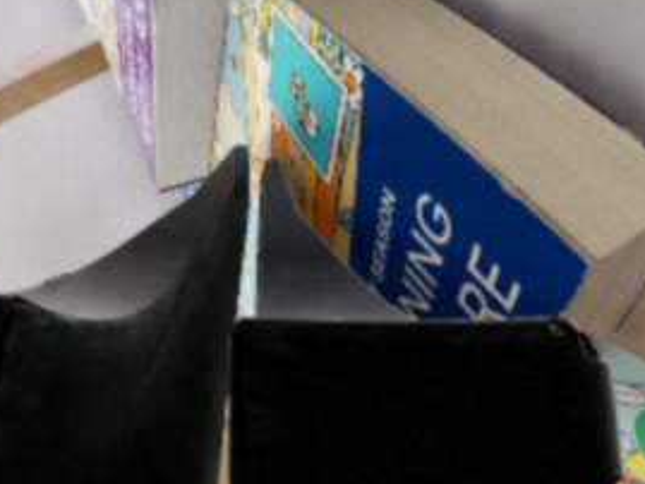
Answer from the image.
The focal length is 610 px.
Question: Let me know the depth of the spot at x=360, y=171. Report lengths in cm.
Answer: It's about 10.7 cm away.

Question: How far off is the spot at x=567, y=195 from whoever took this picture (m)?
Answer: It's about 0.074 m away.

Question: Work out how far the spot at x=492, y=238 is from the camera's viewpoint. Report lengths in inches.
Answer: Approximately 3.2 in.

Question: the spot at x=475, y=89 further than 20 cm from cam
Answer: nope

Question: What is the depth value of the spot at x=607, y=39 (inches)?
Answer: It's 3.7 in away.

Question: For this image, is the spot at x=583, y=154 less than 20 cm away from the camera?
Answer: yep

